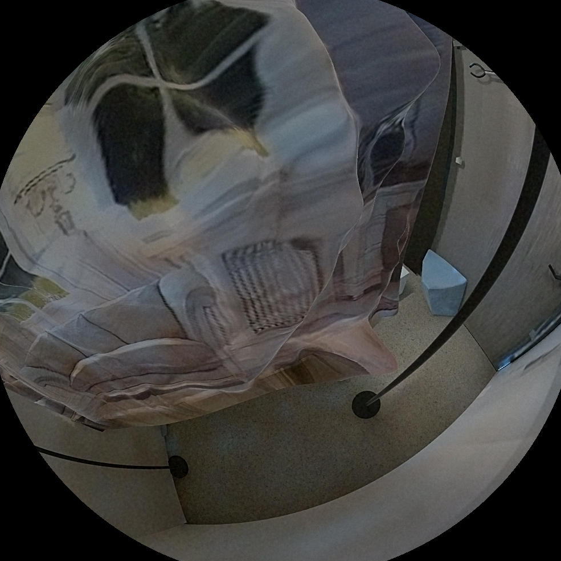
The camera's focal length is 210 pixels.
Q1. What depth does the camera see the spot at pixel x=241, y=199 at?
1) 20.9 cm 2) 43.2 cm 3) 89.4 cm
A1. 1)

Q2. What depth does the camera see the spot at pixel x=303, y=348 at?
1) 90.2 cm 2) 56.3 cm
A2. 2)

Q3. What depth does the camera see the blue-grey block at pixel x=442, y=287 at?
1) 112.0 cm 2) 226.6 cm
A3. 1)

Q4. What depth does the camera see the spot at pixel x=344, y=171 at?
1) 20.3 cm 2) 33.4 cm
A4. 1)

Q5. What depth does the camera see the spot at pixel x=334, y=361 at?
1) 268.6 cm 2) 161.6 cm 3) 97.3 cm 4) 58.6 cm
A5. 4)

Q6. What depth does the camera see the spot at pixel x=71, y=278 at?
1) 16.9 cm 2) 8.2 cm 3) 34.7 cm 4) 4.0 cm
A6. 1)

